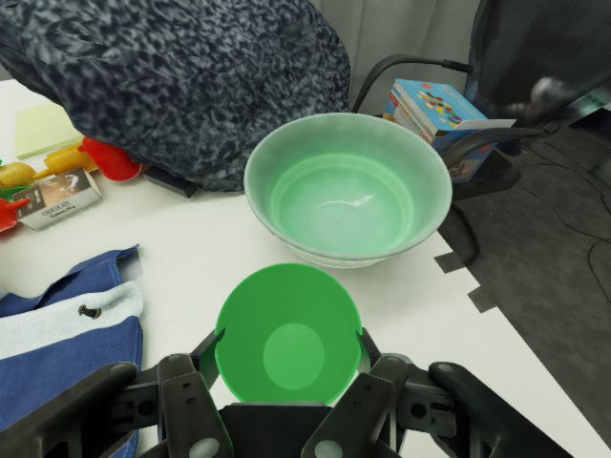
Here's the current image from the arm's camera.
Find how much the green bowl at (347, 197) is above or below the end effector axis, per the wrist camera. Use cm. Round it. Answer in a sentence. According to the wrist camera, the green bowl sits relative to the claw's center line at 10 centimeters up.
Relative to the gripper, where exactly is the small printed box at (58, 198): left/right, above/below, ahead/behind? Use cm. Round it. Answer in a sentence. Expressed in the hand's own frame, the displacement to the small printed box is 27 centimeters left, 10 centimeters up and 13 centimeters forward.
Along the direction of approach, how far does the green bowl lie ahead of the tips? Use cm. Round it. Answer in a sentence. Moving straight along its axis, the tool tip reaches the level of the green bowl after 14 centimeters.
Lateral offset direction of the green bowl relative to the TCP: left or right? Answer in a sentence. In the photo, the green bowl is found to the right of the gripper.
